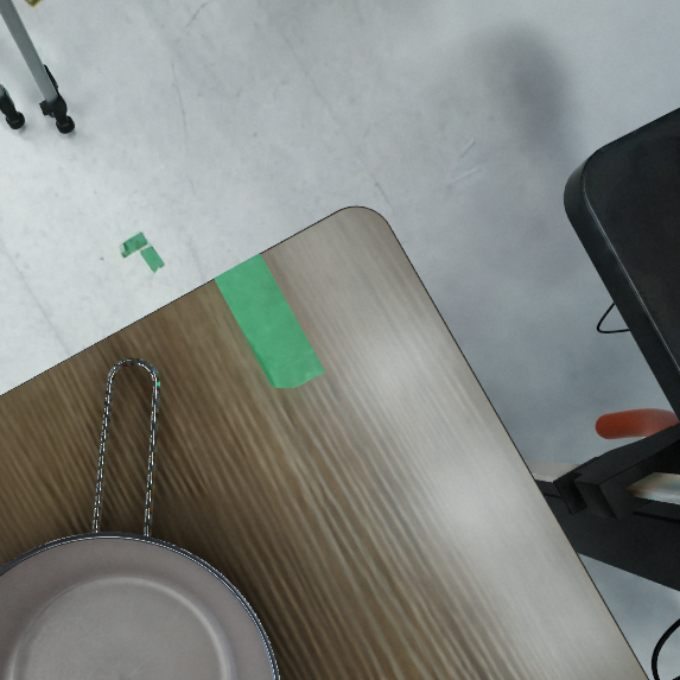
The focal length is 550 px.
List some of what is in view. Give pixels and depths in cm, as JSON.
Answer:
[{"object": "silver pan", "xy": [170, 617], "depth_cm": 21.5}]

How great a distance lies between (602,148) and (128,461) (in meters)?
0.252

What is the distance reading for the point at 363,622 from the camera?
0.740ft

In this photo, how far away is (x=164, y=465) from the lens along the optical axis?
22.7 centimetres

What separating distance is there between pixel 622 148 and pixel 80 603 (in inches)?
12.28

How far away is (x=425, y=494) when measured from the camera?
239mm

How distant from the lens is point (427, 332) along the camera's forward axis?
0.252 meters

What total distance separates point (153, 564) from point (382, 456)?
108mm

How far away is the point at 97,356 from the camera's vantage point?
0.232m

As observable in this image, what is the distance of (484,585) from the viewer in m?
0.235

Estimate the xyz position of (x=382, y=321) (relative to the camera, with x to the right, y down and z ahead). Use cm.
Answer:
(1.7, -0.6, 25.1)

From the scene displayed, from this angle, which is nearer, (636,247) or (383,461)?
(383,461)

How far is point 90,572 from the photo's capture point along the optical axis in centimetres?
21.0

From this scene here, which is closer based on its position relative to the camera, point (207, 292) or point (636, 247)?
point (207, 292)

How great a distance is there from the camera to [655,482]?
0.286 m

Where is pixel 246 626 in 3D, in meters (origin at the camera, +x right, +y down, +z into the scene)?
(-0.038, 0.115, 0.202)

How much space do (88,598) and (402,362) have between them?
0.562 ft
